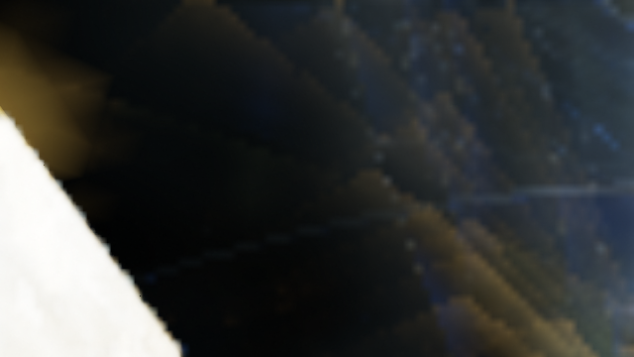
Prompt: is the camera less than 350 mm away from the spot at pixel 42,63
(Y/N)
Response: N

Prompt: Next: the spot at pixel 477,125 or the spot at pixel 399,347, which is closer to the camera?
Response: spot at pixel 477,125

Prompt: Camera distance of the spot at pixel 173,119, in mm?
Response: 580

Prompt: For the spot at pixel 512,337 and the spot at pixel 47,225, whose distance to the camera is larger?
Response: spot at pixel 512,337

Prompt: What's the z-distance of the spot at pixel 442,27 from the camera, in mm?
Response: 544

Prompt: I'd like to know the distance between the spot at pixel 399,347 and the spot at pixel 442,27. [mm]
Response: 436

